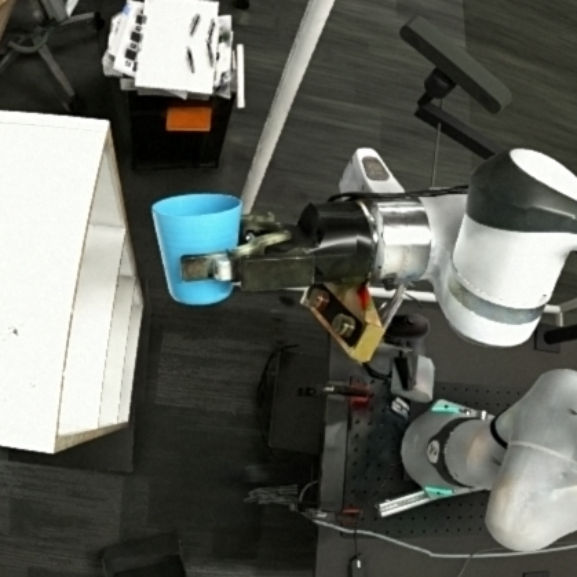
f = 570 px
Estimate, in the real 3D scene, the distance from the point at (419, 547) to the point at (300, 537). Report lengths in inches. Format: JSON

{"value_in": 35.9}

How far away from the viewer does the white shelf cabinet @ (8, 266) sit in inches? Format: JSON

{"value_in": 18.5}

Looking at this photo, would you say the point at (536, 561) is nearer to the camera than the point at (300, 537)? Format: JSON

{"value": true}

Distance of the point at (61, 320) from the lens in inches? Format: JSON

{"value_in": 18.5}

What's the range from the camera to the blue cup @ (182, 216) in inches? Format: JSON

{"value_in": 17.4}

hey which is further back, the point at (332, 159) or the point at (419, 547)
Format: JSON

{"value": "point at (332, 159)"}

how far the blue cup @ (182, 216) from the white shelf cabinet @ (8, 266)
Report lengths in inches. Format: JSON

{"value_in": 6.8}

